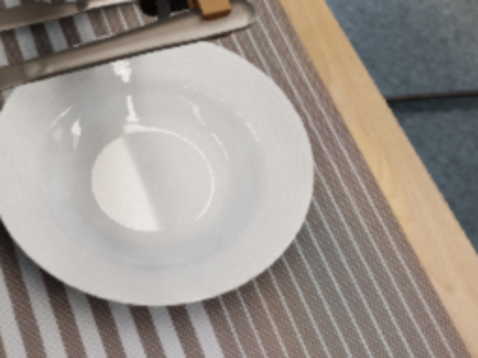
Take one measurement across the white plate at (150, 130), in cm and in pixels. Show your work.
True span ≈ 20.6 cm
Edge pixels: (1, 220), (308, 143)
Apparent span = √((308 - 1)² + (220 - 143)²) = 317 px
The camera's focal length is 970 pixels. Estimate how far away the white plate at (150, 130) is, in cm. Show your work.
Distance = focal length × true span / apparent span = 970 × 20.6 / 317 = 63.0 cm
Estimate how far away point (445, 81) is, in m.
1.564
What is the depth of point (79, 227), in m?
0.618
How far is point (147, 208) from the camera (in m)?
0.641
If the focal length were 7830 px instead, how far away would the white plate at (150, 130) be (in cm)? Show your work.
Distance = focal length × true span / apparent span = 7830 × 20.6 / 317 = 508.8 cm
